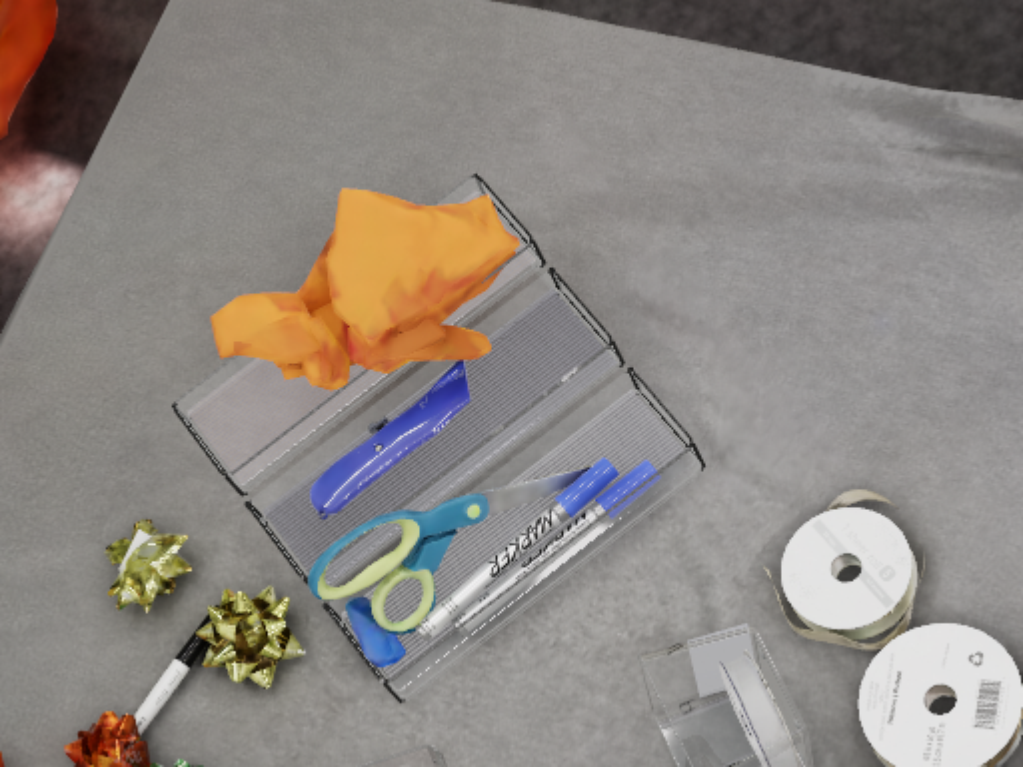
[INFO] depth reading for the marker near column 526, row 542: 2.03 m.
